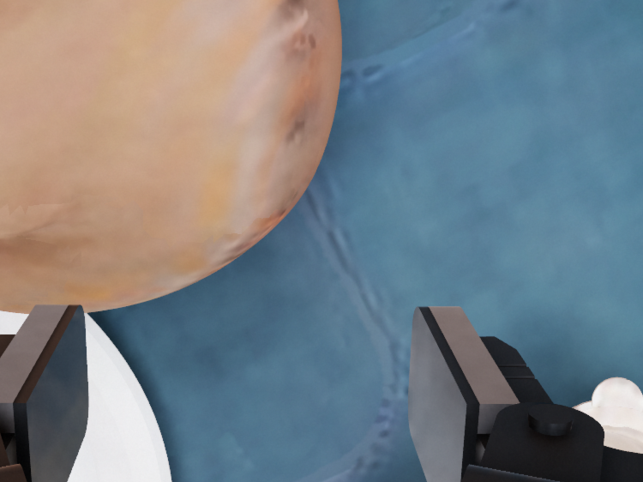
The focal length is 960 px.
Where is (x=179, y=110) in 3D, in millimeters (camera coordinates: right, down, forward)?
(-31, -28, 209)

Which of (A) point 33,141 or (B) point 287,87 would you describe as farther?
(B) point 287,87

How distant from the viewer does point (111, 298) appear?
243mm

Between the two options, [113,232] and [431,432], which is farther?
[113,232]

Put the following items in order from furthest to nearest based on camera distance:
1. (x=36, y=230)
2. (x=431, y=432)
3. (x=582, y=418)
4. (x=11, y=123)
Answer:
(x=36, y=230) > (x=11, y=123) > (x=431, y=432) > (x=582, y=418)

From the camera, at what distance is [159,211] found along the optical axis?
0.221 metres

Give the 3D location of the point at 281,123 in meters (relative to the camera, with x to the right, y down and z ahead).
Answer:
(-0.010, -0.028, 0.234)

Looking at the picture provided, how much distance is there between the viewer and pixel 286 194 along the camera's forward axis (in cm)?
24.8

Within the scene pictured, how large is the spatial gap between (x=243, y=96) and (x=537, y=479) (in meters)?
0.148

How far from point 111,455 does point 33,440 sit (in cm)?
21.9

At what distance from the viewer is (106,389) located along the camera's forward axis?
0.318 m

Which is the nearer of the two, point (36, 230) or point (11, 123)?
point (11, 123)

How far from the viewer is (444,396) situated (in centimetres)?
13.0

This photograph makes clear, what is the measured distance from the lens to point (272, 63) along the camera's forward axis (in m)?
0.225

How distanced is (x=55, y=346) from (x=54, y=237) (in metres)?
0.094

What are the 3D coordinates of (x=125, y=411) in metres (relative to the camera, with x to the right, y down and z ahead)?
(-0.065, 0.057, 0.319)

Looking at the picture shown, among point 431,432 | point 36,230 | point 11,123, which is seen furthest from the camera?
point 36,230

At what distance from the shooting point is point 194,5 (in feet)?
0.691

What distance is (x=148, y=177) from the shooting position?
0.694 feet

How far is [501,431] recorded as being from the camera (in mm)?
109

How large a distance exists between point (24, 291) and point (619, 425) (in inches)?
6.76

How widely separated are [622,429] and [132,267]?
0.508ft
